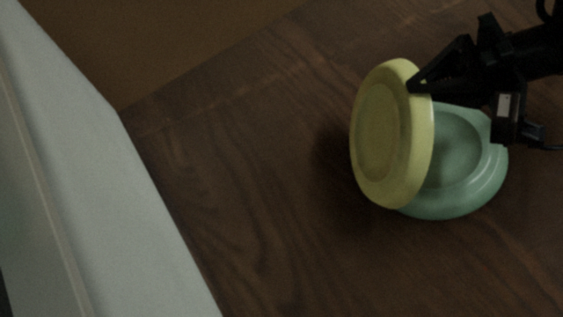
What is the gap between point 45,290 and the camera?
0.321m

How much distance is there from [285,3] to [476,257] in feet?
1.727

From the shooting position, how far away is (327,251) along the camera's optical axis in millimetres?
703

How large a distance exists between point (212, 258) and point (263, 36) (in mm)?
401

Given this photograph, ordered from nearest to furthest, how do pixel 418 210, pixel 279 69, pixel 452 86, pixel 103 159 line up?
pixel 452 86
pixel 103 159
pixel 418 210
pixel 279 69

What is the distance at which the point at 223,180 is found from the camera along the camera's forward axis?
31.58 inches

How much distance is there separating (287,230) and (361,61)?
0.299 meters

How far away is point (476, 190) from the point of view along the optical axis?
669 mm

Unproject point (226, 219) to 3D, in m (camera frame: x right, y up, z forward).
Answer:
(-0.078, -0.086, 0.767)

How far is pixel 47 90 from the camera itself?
0.566 metres

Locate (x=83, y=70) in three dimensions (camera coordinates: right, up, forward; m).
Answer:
(-0.306, 0.135, 0.837)

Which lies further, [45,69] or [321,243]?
[321,243]

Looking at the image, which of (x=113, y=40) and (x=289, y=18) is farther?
(x=289, y=18)

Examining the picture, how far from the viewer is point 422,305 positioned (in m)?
0.637

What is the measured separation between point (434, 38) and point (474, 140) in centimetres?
20.8

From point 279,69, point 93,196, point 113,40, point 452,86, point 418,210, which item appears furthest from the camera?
point 279,69

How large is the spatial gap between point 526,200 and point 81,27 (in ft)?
2.124

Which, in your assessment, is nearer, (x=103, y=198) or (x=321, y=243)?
(x=103, y=198)

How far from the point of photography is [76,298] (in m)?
0.315

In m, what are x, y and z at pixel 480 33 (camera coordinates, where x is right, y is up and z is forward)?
(0.204, 0.129, 0.556)

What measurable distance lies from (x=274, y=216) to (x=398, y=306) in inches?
8.11

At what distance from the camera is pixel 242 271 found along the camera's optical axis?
28.33 inches

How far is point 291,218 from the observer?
0.740 meters
